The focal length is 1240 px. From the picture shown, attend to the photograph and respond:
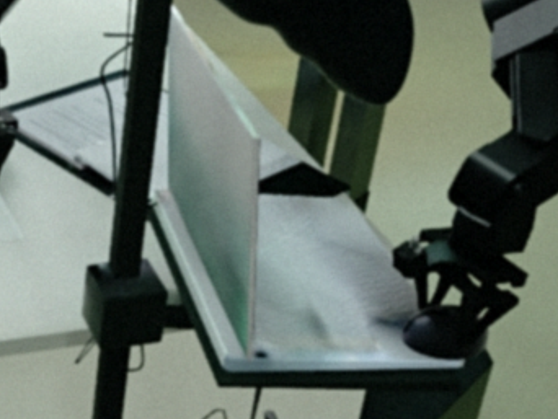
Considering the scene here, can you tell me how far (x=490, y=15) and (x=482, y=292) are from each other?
14.28 inches

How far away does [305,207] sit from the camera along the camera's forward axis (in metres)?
1.564

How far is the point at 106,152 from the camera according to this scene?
1.823m

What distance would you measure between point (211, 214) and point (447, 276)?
25.1 cm

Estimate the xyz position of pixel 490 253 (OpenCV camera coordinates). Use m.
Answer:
(0.207, 0.043, 1.258)

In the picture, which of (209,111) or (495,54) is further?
(495,54)

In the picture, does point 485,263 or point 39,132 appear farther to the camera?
point 39,132

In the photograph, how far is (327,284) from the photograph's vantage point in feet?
4.611

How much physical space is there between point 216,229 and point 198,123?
0.384 feet

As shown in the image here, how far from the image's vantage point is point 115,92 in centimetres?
204.0

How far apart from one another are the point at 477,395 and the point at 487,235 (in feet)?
4.025

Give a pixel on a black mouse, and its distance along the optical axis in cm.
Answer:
(425,325), 132.1 cm

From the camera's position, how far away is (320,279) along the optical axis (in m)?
1.412

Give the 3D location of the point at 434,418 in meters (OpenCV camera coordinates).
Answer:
(0.272, 0.367, 2.256)

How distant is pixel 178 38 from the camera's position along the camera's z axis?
1.367m

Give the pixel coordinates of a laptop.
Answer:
[327,250]

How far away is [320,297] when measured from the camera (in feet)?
4.518

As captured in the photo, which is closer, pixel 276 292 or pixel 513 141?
pixel 513 141

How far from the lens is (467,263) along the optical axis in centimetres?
127.0
